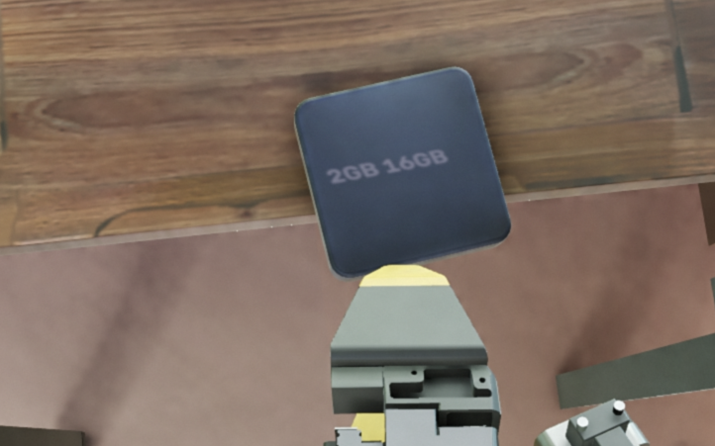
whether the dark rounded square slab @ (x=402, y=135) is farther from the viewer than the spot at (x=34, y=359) No.
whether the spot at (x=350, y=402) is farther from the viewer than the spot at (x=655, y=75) No.
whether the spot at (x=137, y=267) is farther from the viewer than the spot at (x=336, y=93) Yes.
